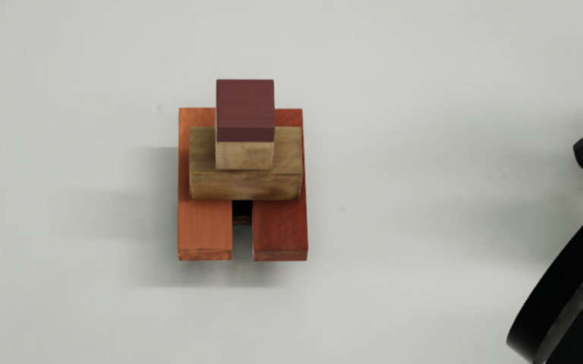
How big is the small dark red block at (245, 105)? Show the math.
Physical span ≈ 3.2 cm
Edge pixels: (245, 79), (245, 141)
Span in pixels = 141 − 79 = 62 px
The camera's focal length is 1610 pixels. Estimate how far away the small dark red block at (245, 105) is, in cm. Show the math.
Distance = focal length × physical span ÷ span in pixels = 1610 × 3.2 ÷ 62 = 83.1 cm
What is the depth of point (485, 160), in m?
0.936
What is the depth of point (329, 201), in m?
0.918
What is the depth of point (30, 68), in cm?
95.3
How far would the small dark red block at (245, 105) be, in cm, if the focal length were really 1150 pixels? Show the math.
Distance = focal length × physical span ÷ span in pixels = 1150 × 3.2 ÷ 62 = 59.4 cm
